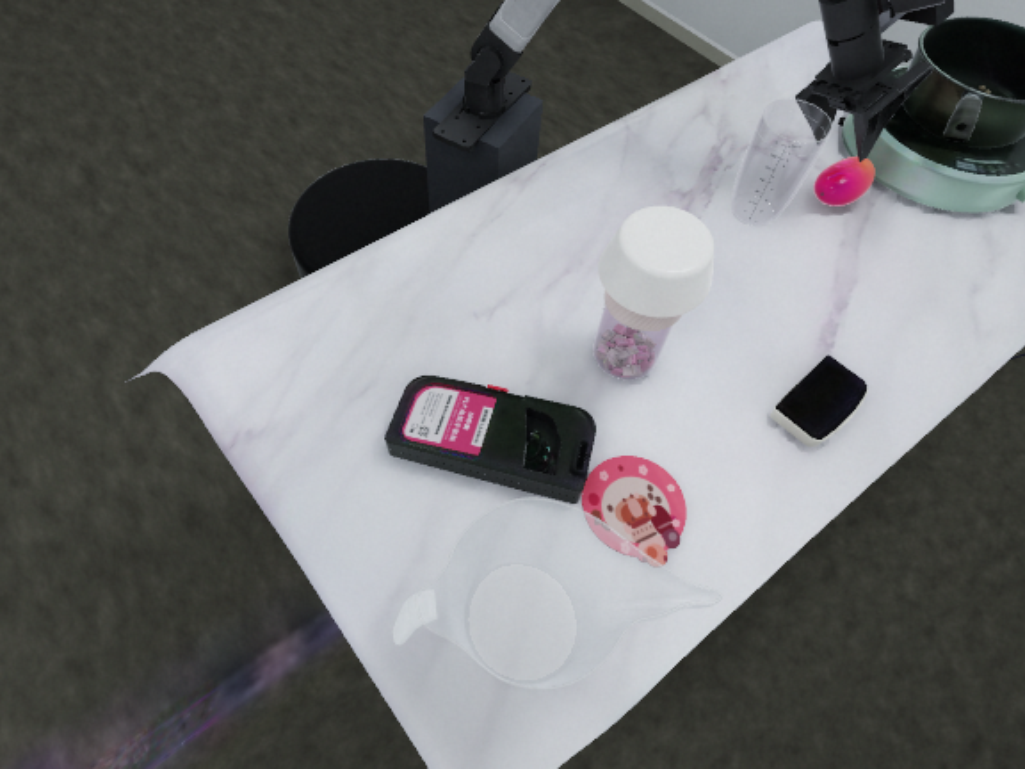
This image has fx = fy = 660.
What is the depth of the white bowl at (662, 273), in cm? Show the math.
Actual size ≈ 10.9 cm
Edges: (600, 261), (713, 261)
Apparent size = 713 − 600 = 113 px
Distance = focal length × actual size / apparent size = 660 × 10.9 / 113 = 63.7 cm
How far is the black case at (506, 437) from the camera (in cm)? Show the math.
Actual size ≈ 21.7 cm
Edges: (397, 409), (590, 459)
Apparent size = √((590 − 397)² + (459 − 409)²) = 199 px
Distance = focal length × actual size / apparent size = 660 × 21.7 / 199 = 72.0 cm
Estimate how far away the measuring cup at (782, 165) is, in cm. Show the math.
Actual size ≈ 8.3 cm
Edges: (747, 148), (805, 177)
Apparent size = √((805 − 747)² + (177 − 148)²) = 65 px
Distance = focal length × actual size / apparent size = 660 × 8.3 / 65 = 84.3 cm
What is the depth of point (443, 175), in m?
1.129
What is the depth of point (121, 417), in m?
1.544
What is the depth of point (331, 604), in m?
0.660
